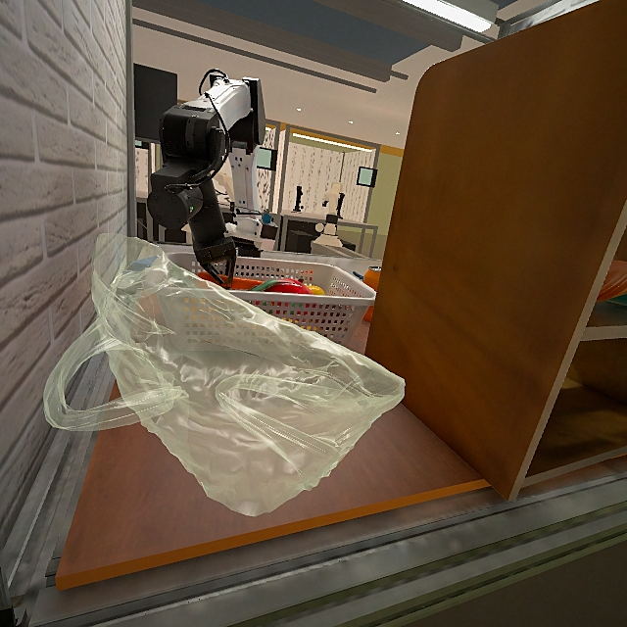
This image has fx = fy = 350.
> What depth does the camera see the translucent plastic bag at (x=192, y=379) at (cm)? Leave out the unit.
43.2
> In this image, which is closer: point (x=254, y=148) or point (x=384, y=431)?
point (x=384, y=431)
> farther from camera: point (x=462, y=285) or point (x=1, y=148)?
point (x=462, y=285)
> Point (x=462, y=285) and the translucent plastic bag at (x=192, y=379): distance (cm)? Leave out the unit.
33.3
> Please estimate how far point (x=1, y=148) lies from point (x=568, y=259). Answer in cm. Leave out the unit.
43.9
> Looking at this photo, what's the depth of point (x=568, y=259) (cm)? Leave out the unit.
27.1
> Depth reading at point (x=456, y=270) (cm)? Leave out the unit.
37.2
